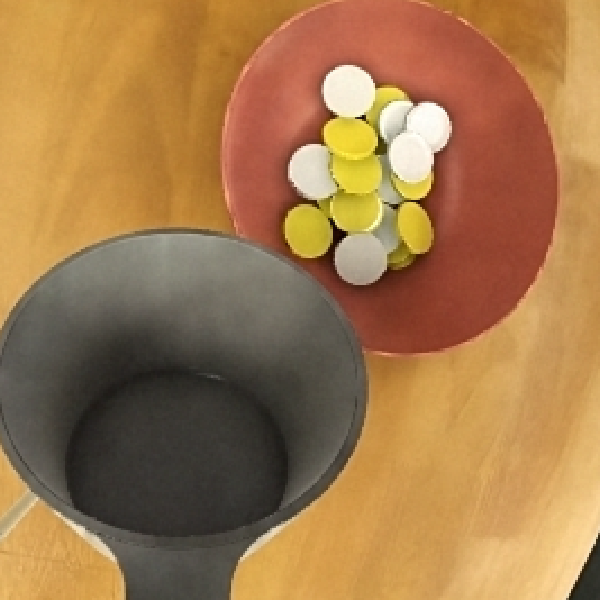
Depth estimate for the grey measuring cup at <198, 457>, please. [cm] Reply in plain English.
Its depth is about 15.9 cm.
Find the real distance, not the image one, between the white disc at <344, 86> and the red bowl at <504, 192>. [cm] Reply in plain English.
approx 10.3 cm
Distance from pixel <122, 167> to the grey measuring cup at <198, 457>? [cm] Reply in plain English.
Somewhere around 17.8 cm.
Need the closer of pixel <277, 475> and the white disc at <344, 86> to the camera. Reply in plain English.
That would be pixel <277, 475>.
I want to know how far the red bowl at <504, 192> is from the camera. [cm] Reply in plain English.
It's about 29.1 cm away.
